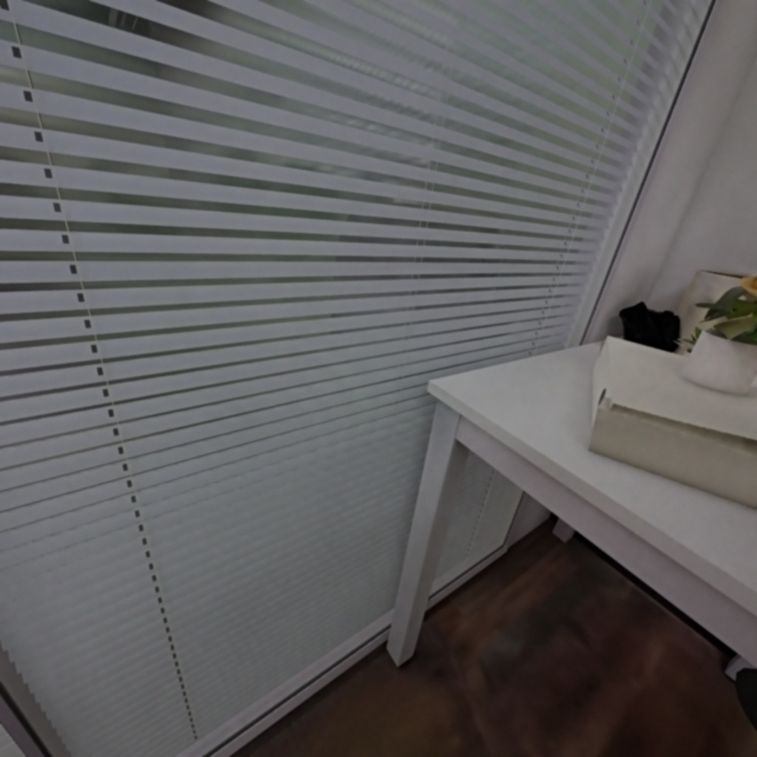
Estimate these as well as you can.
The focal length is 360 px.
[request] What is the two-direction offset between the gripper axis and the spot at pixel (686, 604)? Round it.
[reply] Right 30 centimetres, down 16 centimetres.
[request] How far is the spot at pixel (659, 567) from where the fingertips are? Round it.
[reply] 43 centimetres.
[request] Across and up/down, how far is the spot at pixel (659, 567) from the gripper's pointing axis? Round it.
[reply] Right 28 centimetres, down 13 centimetres.
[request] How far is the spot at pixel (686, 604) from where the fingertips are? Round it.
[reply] 44 centimetres.
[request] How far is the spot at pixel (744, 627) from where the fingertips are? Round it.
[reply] 44 centimetres.
